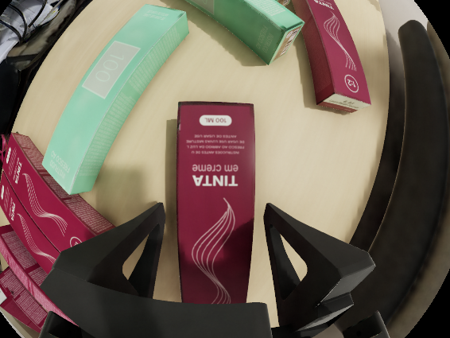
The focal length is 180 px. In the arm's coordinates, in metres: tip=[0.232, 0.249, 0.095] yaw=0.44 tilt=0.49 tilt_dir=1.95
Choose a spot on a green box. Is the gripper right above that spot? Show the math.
Green box: at (99, 123)
Spot straight below the gripper: (213, 205)
Offset right in the picture: about -0.082 m
Offset up in the picture: about 0.058 m
Picture right, in the arm's axes = (cos(yaw), sin(yaw)) = (cos(0.44), sin(0.44)) = (0.905, 0.426)
Picture up, in the arm's axes = (-sin(yaw), cos(yaw)) = (-0.426, 0.905)
Move = offset right * picture right + offset up * picture up = -0.082 * (0.905, 0.426) + 0.058 * (-0.426, 0.905) = (-0.099, 0.018) m
New position = tip + move = (0.232, 0.249) + (-0.099, 0.018) = (0.133, 0.267) m
Length of the move = sqrt((-0.099)^2 + 0.018^2) = 0.101 m
Lined up (within 0.02 m)? 0.101 >= 0.02, so no
